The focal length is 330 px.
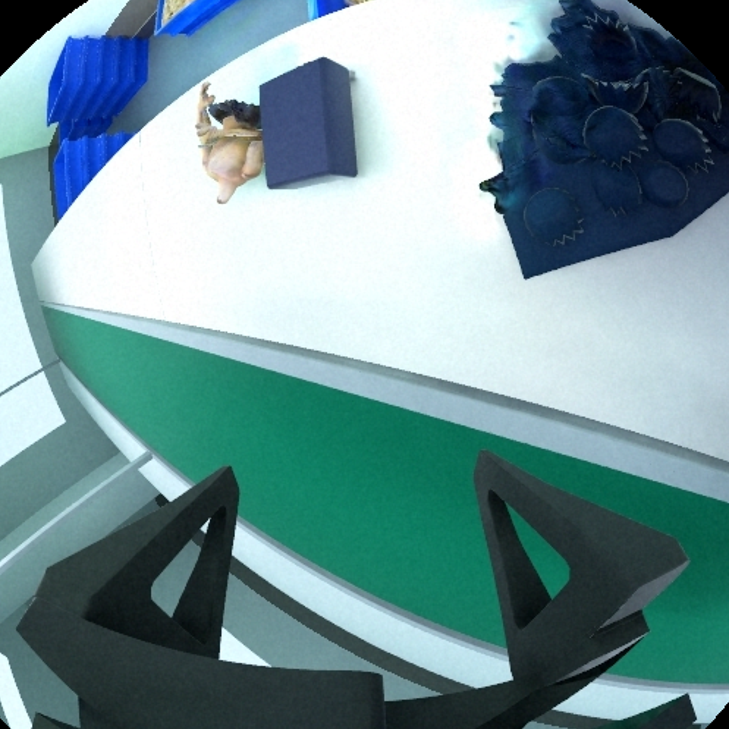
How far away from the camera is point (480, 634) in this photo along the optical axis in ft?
1.396

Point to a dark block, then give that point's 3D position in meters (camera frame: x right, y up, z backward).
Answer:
[320, 99], at (-0.032, 0.205, -0.197)

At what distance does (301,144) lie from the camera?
0.728ft

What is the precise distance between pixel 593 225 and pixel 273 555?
0.900m

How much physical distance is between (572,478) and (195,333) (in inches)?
20.28

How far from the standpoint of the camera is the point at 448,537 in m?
0.367

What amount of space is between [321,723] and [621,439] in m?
0.277

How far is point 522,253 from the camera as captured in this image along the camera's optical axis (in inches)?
8.14

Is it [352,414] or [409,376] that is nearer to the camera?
[409,376]

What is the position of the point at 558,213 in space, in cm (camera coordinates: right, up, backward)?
(12.1, 9.8, -17.0)

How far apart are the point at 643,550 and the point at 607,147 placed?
213 mm

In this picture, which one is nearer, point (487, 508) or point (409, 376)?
point (487, 508)

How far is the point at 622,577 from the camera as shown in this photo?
0.120ft

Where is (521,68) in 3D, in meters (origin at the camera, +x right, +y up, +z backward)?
(0.107, 0.207, -0.145)

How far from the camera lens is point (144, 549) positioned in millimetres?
53

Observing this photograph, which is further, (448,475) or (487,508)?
(448,475)

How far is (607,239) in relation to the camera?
0.169m

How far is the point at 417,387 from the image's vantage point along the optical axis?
0.951 feet
